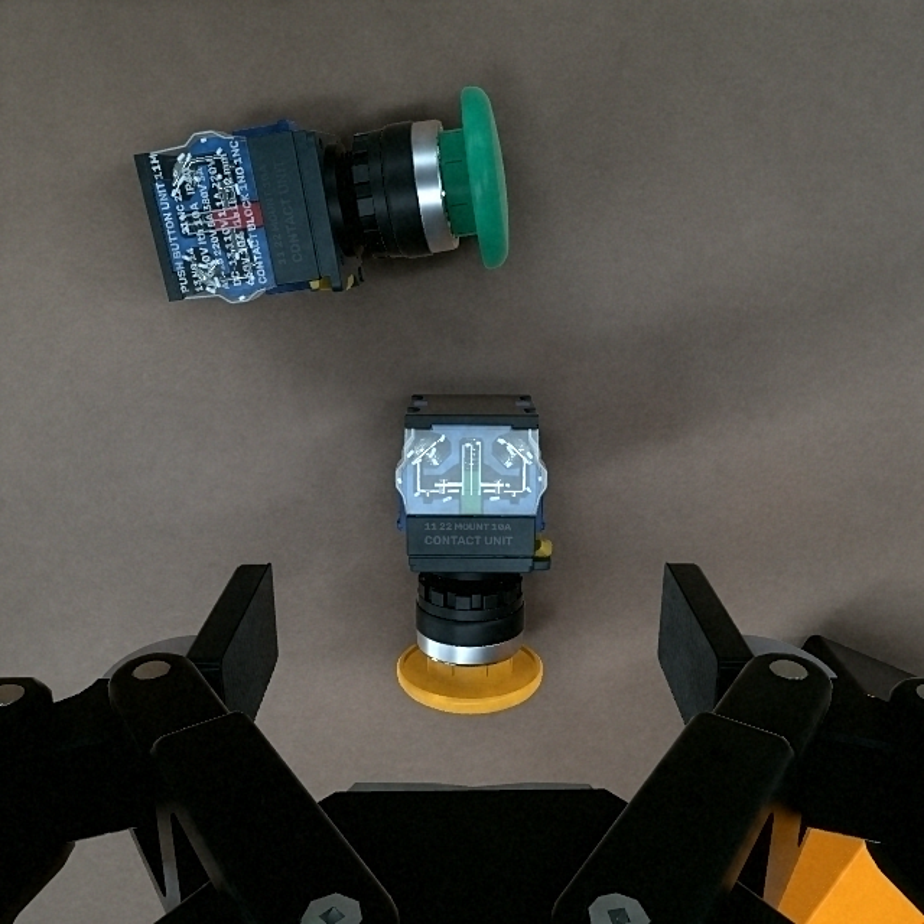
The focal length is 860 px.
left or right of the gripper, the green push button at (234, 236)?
left
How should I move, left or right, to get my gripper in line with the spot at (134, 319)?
left
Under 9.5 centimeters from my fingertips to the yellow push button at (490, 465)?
yes
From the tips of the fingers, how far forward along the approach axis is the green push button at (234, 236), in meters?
approximately 0.037 meters
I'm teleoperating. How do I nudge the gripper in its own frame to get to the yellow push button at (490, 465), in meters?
0.006 meters to the right, 0.014 meters up and 0.037 meters forward
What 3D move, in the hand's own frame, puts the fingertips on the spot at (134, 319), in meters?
0.088 meters to the left, 0.045 meters up and 0.068 meters forward
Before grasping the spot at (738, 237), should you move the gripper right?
yes
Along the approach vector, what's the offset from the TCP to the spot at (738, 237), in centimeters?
approximately 6.8 centimeters
